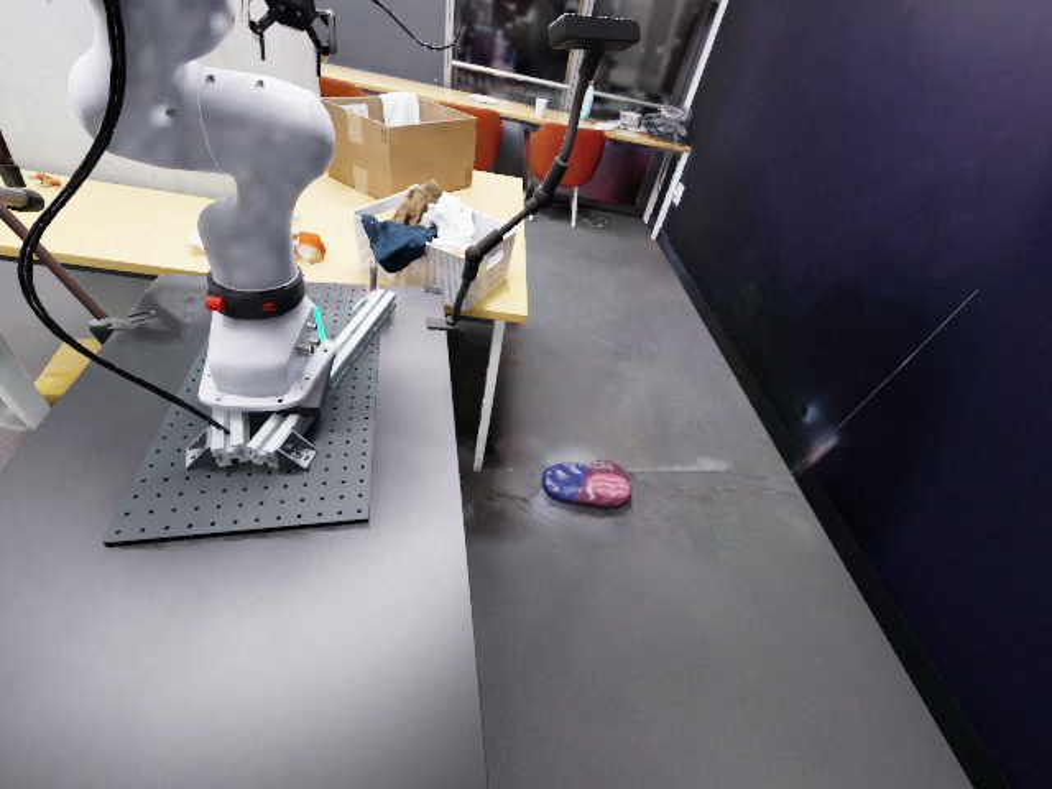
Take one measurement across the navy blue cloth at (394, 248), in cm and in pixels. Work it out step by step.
Real size ≈ 12.4 cm
Endpoints: (391, 272), (399, 223)
Apparent size = √((399 - 391)² + (272 - 223)²) = 50 px
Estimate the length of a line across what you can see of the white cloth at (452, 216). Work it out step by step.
Real size ≈ 13.0 cm
Endpoints: (427, 216), (471, 216)
Apparent size = 471 - 427 = 44 px
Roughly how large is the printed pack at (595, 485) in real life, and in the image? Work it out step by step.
Real size ≈ 35.6 cm
Endpoints: (542, 485), (630, 485)
Apparent size = 630 - 542 = 88 px
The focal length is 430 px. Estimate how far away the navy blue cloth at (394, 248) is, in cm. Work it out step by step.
Depth = focal length × real size / apparent size = 430 × 12.4 / 50 = 106.6 cm
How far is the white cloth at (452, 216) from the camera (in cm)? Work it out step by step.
Depth = focal length × real size / apparent size = 430 × 13.0 / 44 = 127.0 cm
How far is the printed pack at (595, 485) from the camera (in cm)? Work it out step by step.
Depth = focal length × real size / apparent size = 430 × 35.6 / 88 = 174.0 cm
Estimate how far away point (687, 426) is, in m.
2.126
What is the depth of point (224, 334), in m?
0.609
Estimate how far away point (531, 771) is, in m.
1.074
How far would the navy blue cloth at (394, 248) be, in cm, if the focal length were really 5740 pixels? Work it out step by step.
Depth = focal length × real size / apparent size = 5740 × 12.4 / 50 = 1423.5 cm
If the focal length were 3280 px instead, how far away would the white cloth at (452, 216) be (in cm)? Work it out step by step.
Depth = focal length × real size / apparent size = 3280 × 13.0 / 44 = 969.1 cm
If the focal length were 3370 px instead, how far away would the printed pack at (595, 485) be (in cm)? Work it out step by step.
Depth = focal length × real size / apparent size = 3370 × 35.6 / 88 = 1363.3 cm
